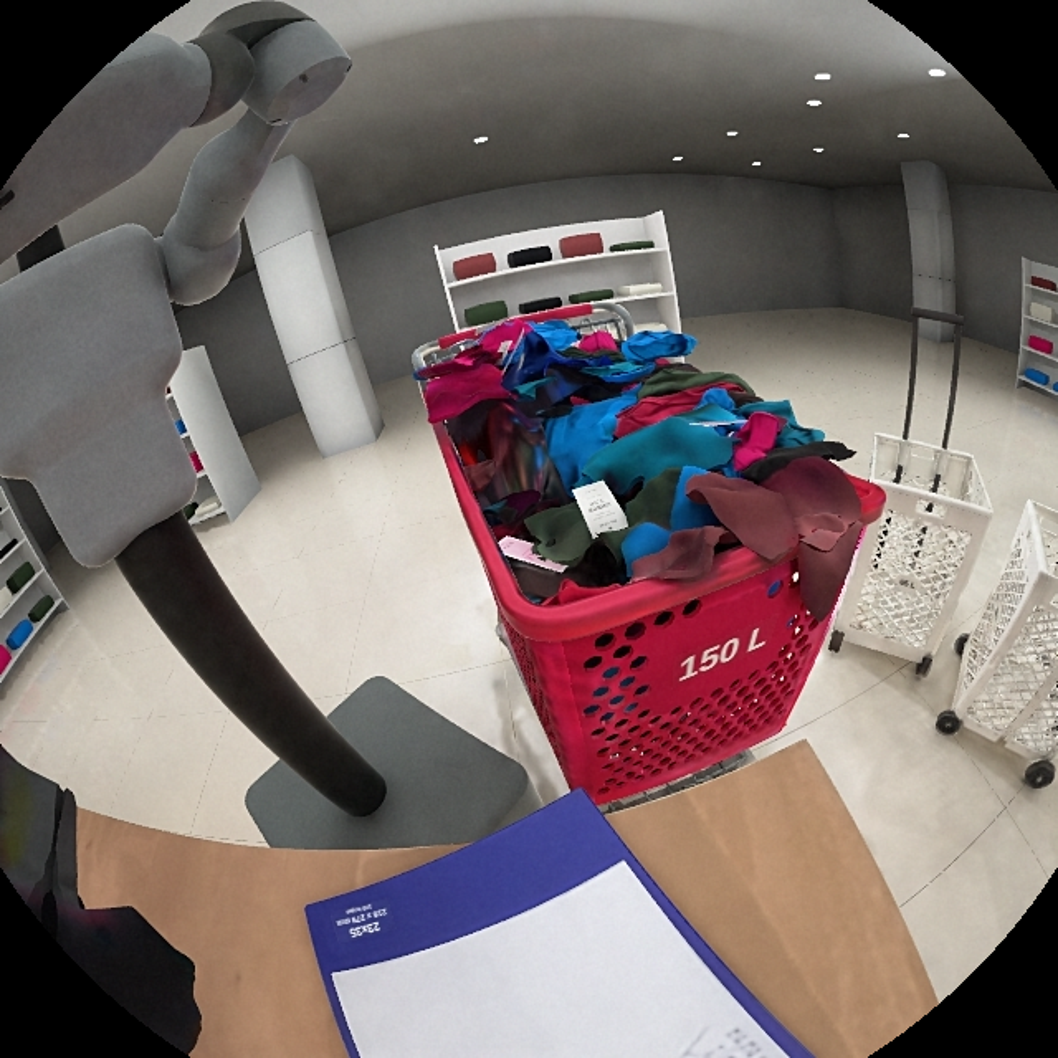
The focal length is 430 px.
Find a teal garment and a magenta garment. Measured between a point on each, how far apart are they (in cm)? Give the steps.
Teal garment: pixel (625, 457), depth ≈ 54.2 cm
Magenta garment: pixel (458, 387), depth ≈ 67.6 cm
Offset in the image plane ≈ 27.7 cm
Depth offset = 67.6 − 54.2 = 13.4 cm
Distance = √(offset in the image plane² + depth offset²) = √(27.7² + 13.4²) = 30.8 cm
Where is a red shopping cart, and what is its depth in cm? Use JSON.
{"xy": [744, 642], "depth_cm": 40.9}
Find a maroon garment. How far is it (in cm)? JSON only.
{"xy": [762, 523], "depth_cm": 36.0}
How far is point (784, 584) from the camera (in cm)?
38.4
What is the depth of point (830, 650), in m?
1.109
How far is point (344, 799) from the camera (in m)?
0.710
